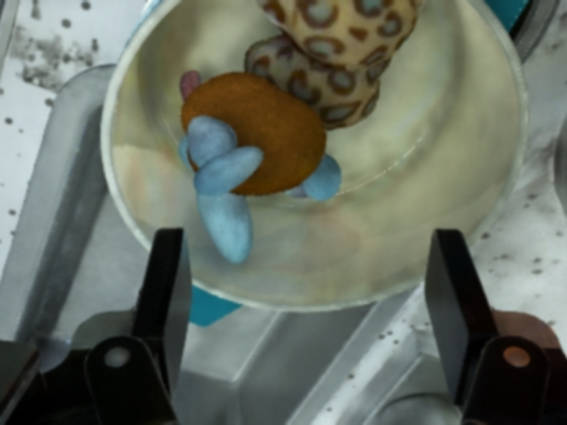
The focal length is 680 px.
**I need the actual distance from the surface at (16, 393) to the surface at (418, 202), not the on-screen one. Round it.**
About 7 inches.

**Report the depth value at the surface at (418, 202). Round it.**
About 10 inches.

**How far back from the lens is the surface at (464, 322)? Round it.**
About 5 inches.

**How far is the surface at (148, 357) to the surface at (37, 241)? Round it.**
About 8 inches.

**Which object, the surface at (383, 102) or the surface at (148, 357), has more distance to the camera?**
The surface at (383, 102).

**Which sits closer to the camera, the surface at (37, 241) or the surface at (310, 272), in this frame?**
The surface at (310, 272).

**How far off is the surface at (16, 393) from whoever took this picture? Round it.**
About 4 inches.

